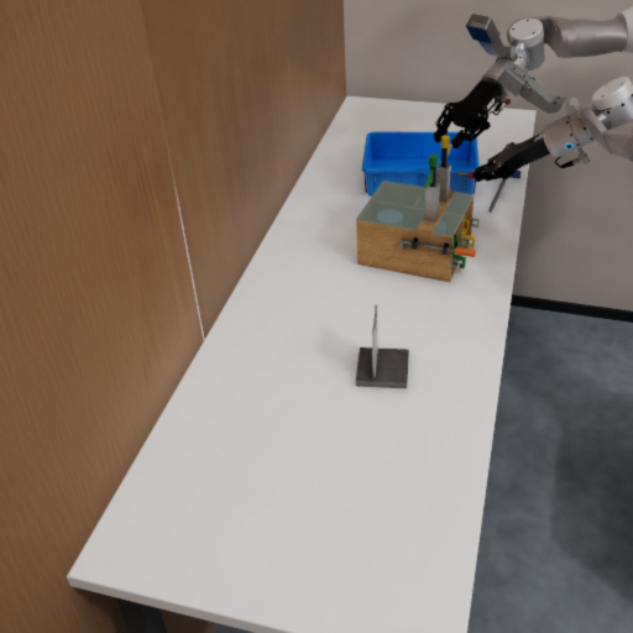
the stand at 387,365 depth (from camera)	1.27 m.
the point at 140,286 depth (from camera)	1.11 m.
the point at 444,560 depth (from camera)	1.00 m.
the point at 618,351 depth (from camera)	2.18 m.
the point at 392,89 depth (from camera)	2.06 m.
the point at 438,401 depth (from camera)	1.22 m.
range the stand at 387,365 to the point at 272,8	0.71 m.
